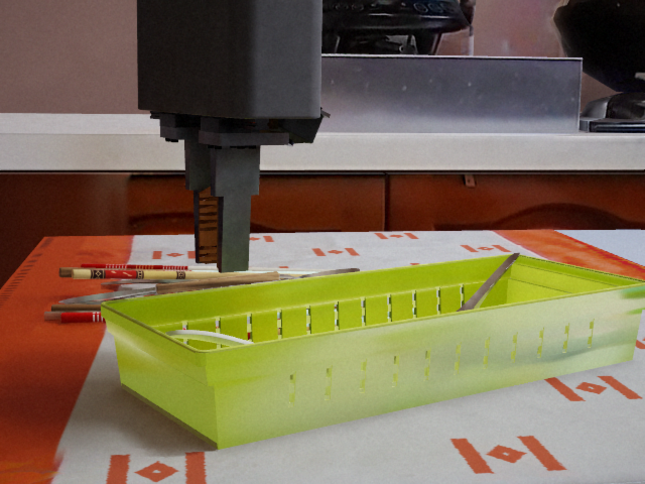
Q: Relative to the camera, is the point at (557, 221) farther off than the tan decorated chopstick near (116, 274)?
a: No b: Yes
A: b
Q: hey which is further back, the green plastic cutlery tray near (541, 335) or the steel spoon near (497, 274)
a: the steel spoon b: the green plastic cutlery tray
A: a
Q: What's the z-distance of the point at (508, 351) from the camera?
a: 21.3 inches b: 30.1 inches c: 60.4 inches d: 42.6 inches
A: a
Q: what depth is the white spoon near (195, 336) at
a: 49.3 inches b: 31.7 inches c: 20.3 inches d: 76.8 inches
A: c
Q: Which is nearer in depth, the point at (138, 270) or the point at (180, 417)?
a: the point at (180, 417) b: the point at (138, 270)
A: a
